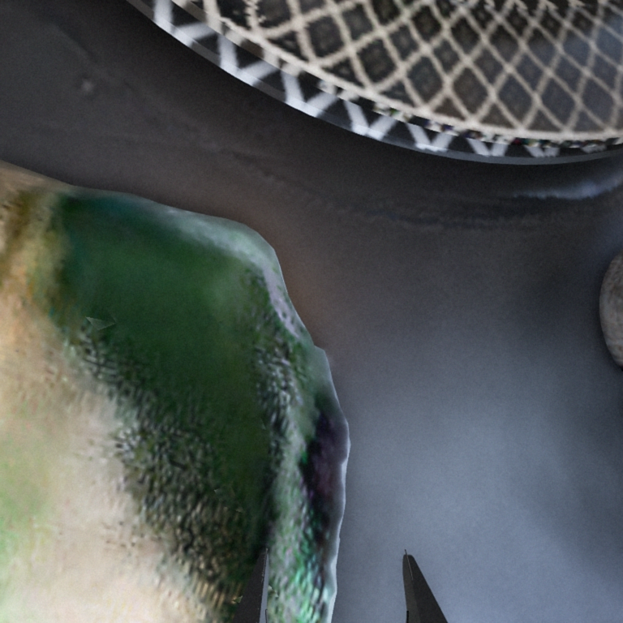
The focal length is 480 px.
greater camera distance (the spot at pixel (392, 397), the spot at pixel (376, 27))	The spot at pixel (392, 397).
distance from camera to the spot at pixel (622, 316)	135 mm.
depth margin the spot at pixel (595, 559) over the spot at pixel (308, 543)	23 mm.
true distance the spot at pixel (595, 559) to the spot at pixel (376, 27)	150 mm.
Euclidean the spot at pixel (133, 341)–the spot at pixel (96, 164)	43 mm.
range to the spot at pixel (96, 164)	113 mm.
